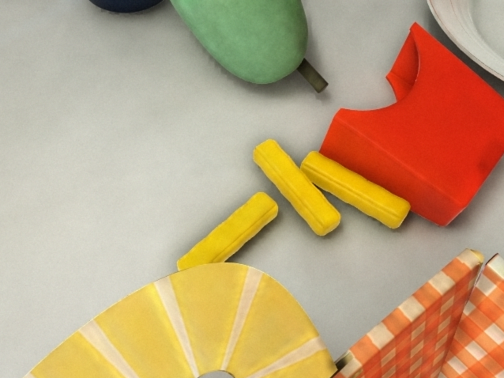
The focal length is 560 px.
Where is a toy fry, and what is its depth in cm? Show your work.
Location: (392, 206)
Opposite edges: (303, 160), (405, 217)
Size in the image = sqrt((405 - 303)^2 + (217 - 160)^2) = 117 px
Physical size: about 5.3 cm
Distance from the camera = focal length * physical size / size in the image = 560 * 5.3 / 117 = 25.4 cm
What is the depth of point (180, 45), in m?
0.306
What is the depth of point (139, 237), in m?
0.256
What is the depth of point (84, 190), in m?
0.266
